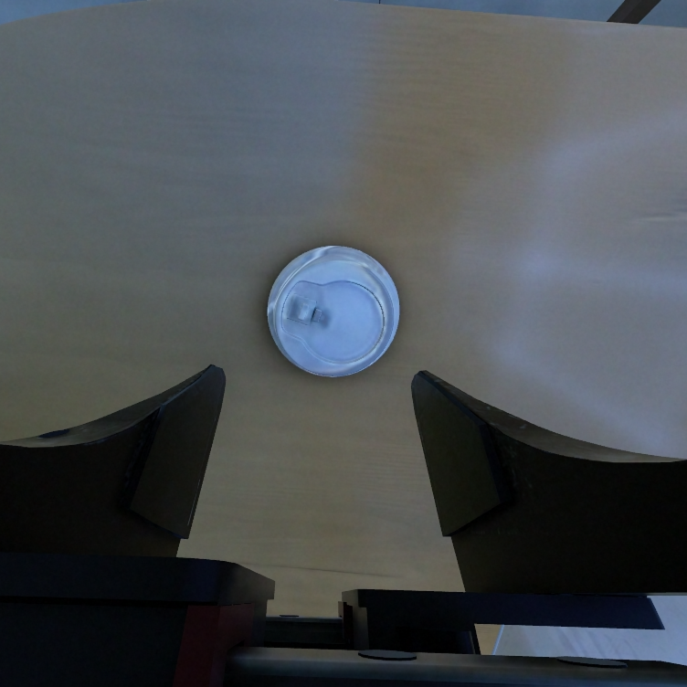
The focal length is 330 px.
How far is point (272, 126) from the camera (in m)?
0.171
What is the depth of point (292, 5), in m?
0.154
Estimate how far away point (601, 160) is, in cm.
17.1
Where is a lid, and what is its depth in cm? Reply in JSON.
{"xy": [344, 306], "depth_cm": 18.5}
